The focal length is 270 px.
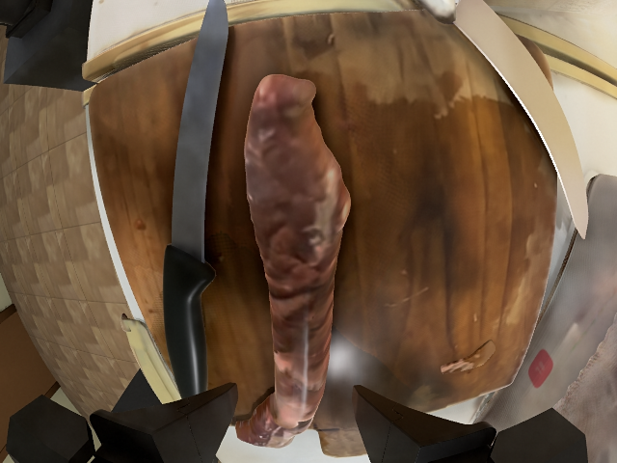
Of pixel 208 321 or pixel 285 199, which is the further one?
pixel 208 321

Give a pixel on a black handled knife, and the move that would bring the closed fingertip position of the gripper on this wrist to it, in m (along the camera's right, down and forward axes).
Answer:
(186, 309), offset (-0.062, -0.039, 0.015)

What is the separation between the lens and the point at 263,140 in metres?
0.11

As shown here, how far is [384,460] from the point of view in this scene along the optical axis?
0.234 ft

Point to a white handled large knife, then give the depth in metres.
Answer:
[530, 91], 0.104 metres

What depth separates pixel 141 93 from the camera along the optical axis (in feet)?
0.39

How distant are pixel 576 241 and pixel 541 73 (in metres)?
0.16

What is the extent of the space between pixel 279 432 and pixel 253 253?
14.6 centimetres

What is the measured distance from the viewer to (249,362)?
0.17 meters

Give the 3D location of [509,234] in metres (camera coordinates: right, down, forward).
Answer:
(0.127, 0.002, 0.137)

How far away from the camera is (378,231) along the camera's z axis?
13.8 centimetres

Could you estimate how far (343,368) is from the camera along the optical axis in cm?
16.6

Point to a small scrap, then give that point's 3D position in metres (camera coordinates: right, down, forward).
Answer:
[477, 357], at (0.129, 0.096, 0.161)

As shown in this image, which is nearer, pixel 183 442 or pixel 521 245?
pixel 183 442

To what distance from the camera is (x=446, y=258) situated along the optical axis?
0.462ft

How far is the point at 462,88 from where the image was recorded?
113 mm

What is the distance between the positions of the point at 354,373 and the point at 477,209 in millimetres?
134

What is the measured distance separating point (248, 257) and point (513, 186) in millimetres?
163

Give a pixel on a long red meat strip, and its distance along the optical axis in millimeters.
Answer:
(287, 227), 118 millimeters

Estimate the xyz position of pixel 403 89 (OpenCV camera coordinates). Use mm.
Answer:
(48, -71, 116)

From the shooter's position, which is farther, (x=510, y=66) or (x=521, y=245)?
(x=521, y=245)
